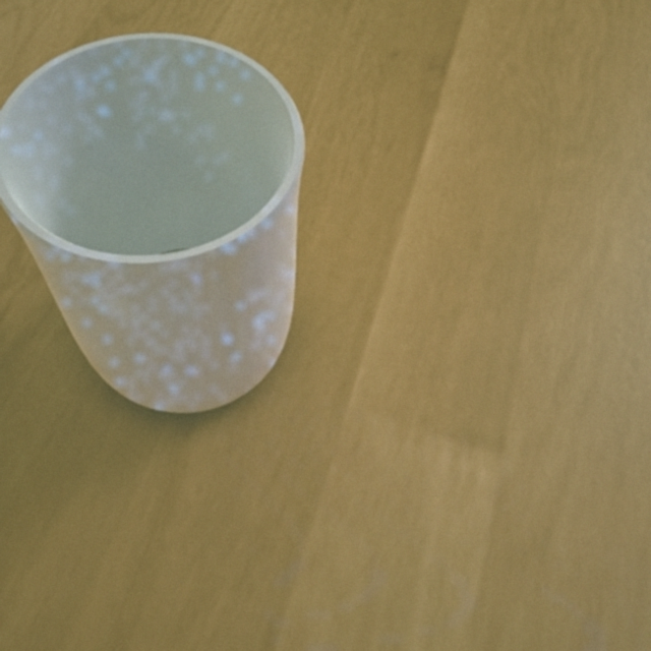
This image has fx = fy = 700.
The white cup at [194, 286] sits 150 mm from the camera.
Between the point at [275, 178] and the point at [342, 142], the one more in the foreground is the point at [275, 178].
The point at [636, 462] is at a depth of 221 mm.
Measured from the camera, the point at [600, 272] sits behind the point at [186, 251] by 115 mm.
